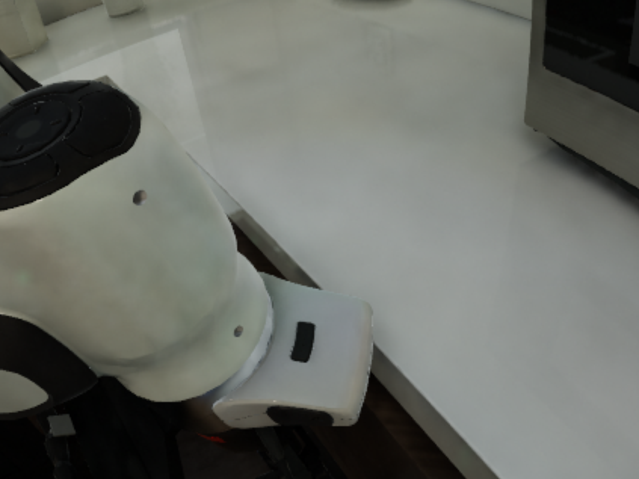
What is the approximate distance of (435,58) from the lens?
672mm

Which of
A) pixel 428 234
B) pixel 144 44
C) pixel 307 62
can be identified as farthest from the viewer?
pixel 144 44

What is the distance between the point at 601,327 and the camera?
1.054ft

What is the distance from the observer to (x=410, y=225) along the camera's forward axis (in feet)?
1.356

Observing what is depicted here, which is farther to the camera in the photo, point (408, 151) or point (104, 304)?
point (408, 151)

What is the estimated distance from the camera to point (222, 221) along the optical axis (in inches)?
8.33

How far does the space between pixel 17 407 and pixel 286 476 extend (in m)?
0.136

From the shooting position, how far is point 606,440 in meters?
0.260

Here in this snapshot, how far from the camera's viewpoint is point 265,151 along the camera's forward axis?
1.704ft

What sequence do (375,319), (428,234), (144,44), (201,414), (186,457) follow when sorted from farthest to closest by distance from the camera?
(186,457) → (144,44) → (428,234) → (375,319) → (201,414)

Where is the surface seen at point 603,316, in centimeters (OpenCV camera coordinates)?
(19.1, 4.6, 32.8)

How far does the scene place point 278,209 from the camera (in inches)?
17.49

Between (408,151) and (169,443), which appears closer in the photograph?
(169,443)

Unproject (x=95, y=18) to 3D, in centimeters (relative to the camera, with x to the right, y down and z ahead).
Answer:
(-49.1, -51.6, 110.0)

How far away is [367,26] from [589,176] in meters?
0.464

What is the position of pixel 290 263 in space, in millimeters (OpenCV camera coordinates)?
(-21, 18, 406)

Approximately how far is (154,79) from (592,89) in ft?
1.837

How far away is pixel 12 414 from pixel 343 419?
6.11 inches

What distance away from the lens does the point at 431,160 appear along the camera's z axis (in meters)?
0.482

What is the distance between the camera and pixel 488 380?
300mm

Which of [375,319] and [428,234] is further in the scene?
[428,234]

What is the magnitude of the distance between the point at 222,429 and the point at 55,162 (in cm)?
16.8

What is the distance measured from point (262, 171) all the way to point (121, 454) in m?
0.294
